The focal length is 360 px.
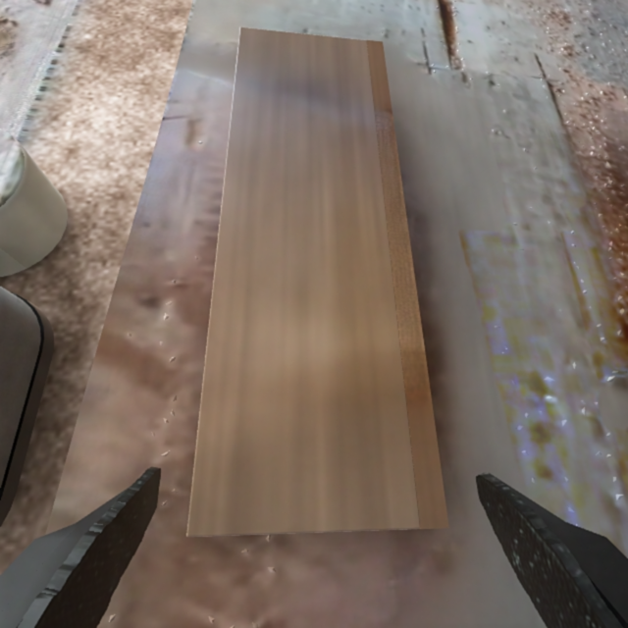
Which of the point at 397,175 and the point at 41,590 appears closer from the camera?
the point at 41,590

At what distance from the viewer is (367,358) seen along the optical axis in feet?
0.43

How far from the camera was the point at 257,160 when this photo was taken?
0.527ft

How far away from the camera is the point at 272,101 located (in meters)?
0.18

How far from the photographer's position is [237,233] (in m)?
0.14

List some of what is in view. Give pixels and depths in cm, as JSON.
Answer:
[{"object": "light brown wood plank", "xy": [332, 362], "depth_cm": 12.8}]

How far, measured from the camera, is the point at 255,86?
0.18m

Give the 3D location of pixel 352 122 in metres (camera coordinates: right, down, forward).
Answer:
(0.019, -0.095, 0.176)

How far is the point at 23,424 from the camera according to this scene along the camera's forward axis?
742 mm

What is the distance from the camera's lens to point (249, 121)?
16.9cm

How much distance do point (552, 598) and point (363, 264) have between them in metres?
0.11

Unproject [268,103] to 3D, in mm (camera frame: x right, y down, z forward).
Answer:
(-22, -103, 175)

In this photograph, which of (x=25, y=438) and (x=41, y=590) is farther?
(x=25, y=438)

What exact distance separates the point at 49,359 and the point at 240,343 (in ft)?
3.00

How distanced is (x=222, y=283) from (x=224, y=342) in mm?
24

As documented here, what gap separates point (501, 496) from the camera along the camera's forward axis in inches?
3.78

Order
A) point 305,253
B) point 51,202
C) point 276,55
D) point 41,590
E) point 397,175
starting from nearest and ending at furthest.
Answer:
point 41,590 → point 305,253 → point 397,175 → point 276,55 → point 51,202

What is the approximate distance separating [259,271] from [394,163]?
0.09 m
